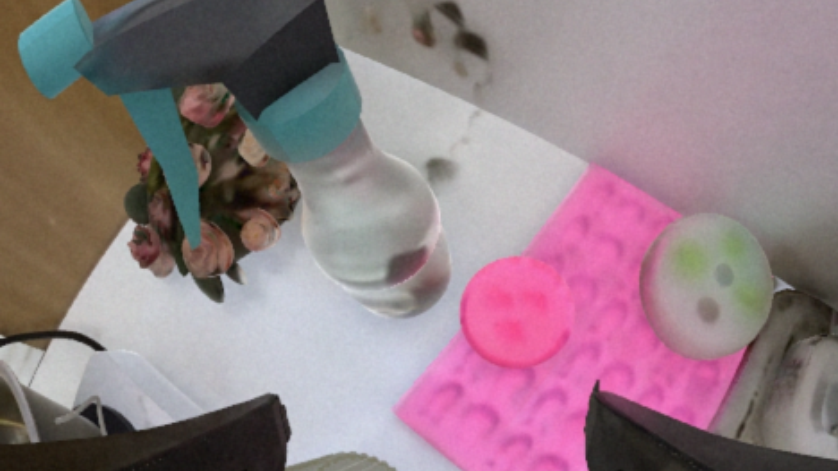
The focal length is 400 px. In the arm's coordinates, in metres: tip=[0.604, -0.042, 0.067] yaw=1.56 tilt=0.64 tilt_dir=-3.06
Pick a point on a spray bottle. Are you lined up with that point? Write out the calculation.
Spray bottle: pixel (380, 222)
Where the gripper would land if it went straight down: (463, 409)
Gap right in the picture ≈ -0.021 m
Gap up in the picture ≈ 0.059 m
Picture right, in the arm's axes = (cos(yaw), sin(yaw)) = (cos(1.56), sin(1.56)) = (0.011, 1.000)
Picture up, in the arm's axes = (-sin(yaw), cos(yaw)) = (-1.000, 0.011)
Move = gap right × picture right + gap up × picture up = -0.021 × (0.011, 1.000) + 0.059 × (-1.000, 0.011) = (-0.059, -0.020) m
New position = tip + move = (0.604, -0.042) + (-0.059, -0.020) = (0.545, -0.062) m
Distance to move = √((-0.059)² + (-0.020)²) = 0.062 m
Lined up (within 0.02 m)? 0.062 ≥ 0.02, so no
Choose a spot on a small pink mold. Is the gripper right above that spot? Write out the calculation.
Small pink mold: pixel (498, 299)
Where the gripper would land if it went straight down: (463, 409)
Gap right in the picture ≈ 0.017 m
Gap up in the picture ≈ 0.051 m
Picture right, in the arm's axes = (cos(yaw), sin(yaw)) = (cos(1.56), sin(1.56)) = (0.011, 1.000)
Picture up, in the arm's axes = (-sin(yaw), cos(yaw)) = (-1.000, 0.011)
Move = gap right × picture right + gap up × picture up = 0.017 × (0.011, 1.000) + 0.051 × (-1.000, 0.011) = (-0.051, 0.018) m
New position = tip + move = (0.604, -0.042) + (-0.051, 0.018) = (0.553, -0.024) m
Distance to move = √((-0.051)² + 0.018²) = 0.054 m
Lined up (within 0.02 m)? 0.054 ≥ 0.02, so no
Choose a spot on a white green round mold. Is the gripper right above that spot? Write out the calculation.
White green round mold: pixel (722, 314)
Where the gripper would land if it went straight down: (463, 409)
Gap right in the picture ≈ 0.124 m
Gap up in the picture ≈ 0.031 m
Picture right, in the arm's axes = (cos(yaw), sin(yaw)) = (cos(1.56), sin(1.56)) = (0.011, 1.000)
Picture up, in the arm's axes = (-sin(yaw), cos(yaw)) = (-1.000, 0.011)
Move = gap right × picture right + gap up × picture up = 0.124 × (0.011, 1.000) + 0.031 × (-1.000, 0.011) = (-0.030, 0.124) m
New position = tip + move = (0.604, -0.042) + (-0.030, 0.124) = (0.574, 0.082) m
Distance to move = √((-0.030)² + 0.124²) = 0.128 m
Lined up (within 0.02 m)? 0.128 ≥ 0.02, so no
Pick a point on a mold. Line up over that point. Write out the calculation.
Mold: pixel (822, 394)
Where the gripper would land if it went straight down: (463, 409)
Gap right in the picture ≈ 0.177 m
Gap up in the picture ≈ -0.020 m, ignoring height (the point only appears above the landing spot because of the viewpoint)
Picture right, in the arm's axes = (cos(yaw), sin(yaw)) = (cos(1.56), sin(1.56)) = (0.011, 1.000)
Picture up, in the arm's axes = (-sin(yaw), cos(yaw)) = (-1.000, 0.011)
Move = gap right × picture right + gap up × picture up = 0.177 × (0.011, 1.000) + (-0.020) × (-1.000, 0.011) = (0.022, 0.177) m
New position = tip + move = (0.604, -0.042) + (0.022, 0.177) = (0.626, 0.135) m
Distance to move = √(0.022² + 0.177²) = 0.178 m
Already lined up (within 0.02 m)? 0.178 ≥ 0.02, so no
